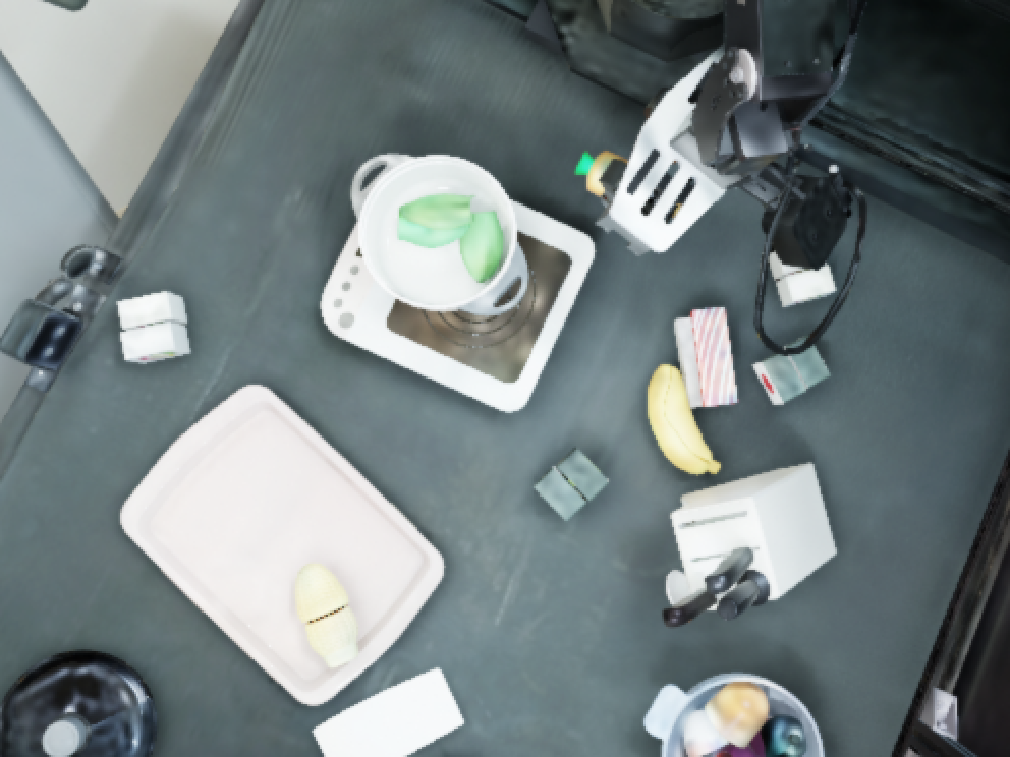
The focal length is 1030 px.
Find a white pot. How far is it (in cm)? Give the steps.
Pixel: (410, 279)
Opposite edges: (358, 235), (516, 235)
Apparent size = 516 - 358 = 158 px
Actual size ≈ 11.5 cm
Distance from the camera = focal length * actual size / apparent size = 1030 * 11.5 / 158 = 75.0 cm
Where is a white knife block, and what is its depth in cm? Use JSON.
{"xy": [799, 515], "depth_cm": 76.4}
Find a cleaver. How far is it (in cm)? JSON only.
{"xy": [398, 721], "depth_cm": 78.6}
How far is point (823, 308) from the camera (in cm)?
86.0
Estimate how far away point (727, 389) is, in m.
0.810
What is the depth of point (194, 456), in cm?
79.3
